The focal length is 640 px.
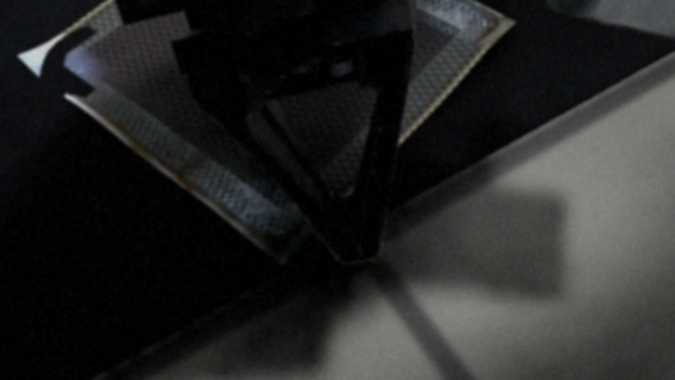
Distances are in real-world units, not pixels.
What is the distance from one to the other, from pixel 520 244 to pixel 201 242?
10.9 cm

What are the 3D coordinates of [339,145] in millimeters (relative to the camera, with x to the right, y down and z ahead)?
(1, -16, 238)

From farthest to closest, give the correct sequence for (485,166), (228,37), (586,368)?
1. (485,166)
2. (586,368)
3. (228,37)

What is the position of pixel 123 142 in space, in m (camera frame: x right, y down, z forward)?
(-0.081, -0.018, 0.242)

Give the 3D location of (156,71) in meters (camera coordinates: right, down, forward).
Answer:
(-0.073, -0.048, 0.260)

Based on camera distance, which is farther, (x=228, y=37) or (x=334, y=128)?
(x=334, y=128)

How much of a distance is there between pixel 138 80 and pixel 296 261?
104 millimetres

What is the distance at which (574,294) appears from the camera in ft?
0.683

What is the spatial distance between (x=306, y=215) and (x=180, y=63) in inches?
2.35

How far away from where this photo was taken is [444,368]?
0.196 metres

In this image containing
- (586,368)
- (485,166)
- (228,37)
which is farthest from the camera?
(485,166)

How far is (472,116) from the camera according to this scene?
245 mm

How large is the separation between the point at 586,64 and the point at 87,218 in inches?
7.85

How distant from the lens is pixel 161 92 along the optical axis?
0.253 meters

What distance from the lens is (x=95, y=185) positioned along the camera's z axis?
0.231 metres

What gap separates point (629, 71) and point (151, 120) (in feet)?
0.619

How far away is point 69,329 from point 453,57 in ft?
0.564

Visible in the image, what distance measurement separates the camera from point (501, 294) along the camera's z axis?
209mm

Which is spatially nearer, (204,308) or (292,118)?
(204,308)

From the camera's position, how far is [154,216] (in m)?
0.224

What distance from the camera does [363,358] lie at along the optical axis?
19.8 centimetres

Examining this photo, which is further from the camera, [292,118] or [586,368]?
[292,118]

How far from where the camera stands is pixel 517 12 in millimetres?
275
